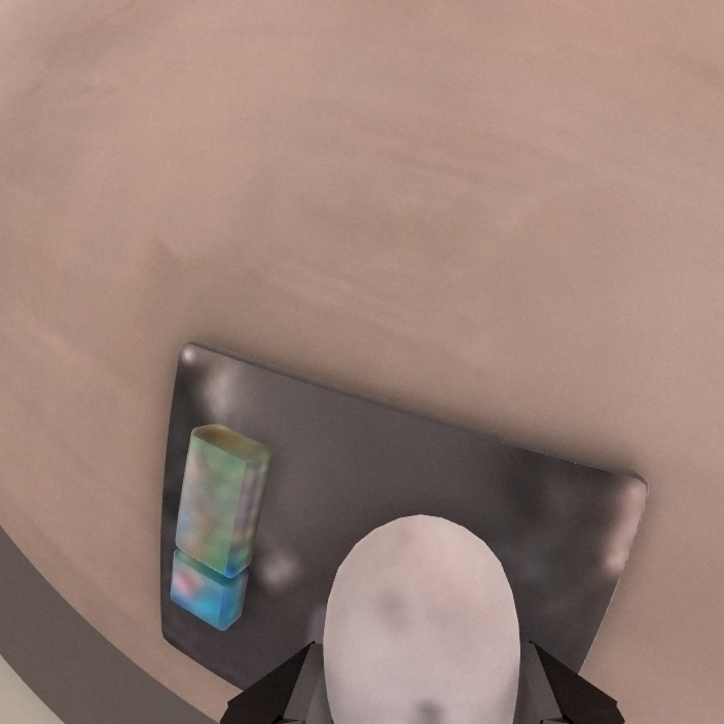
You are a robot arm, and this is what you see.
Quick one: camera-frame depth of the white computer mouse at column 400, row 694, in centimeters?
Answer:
9.7 cm
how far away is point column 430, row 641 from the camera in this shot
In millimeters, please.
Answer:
97 mm
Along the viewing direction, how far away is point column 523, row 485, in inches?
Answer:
5.2 in
